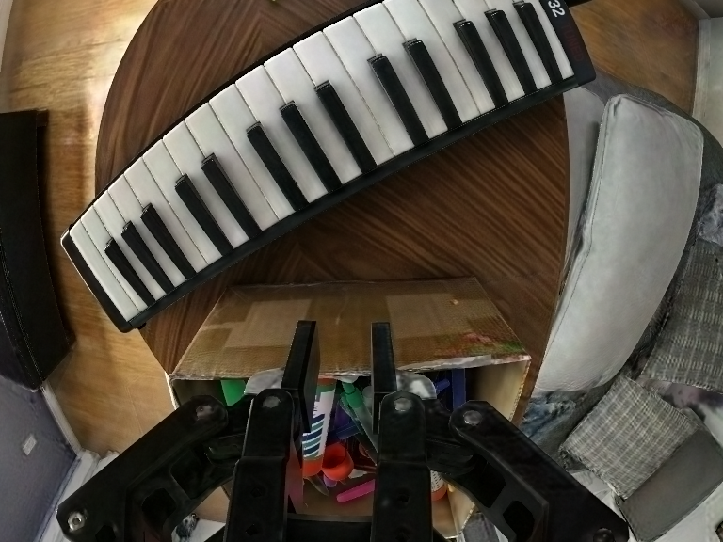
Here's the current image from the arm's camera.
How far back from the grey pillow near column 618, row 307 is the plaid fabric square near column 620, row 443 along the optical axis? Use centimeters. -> 38.0 centimetres.
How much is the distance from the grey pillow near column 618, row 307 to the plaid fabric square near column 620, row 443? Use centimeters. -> 85.3 centimetres.
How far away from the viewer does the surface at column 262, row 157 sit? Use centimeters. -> 17.5 centimetres.
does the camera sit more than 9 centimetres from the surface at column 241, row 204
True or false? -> True.
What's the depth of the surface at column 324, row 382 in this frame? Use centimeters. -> 20.6 centimetres.
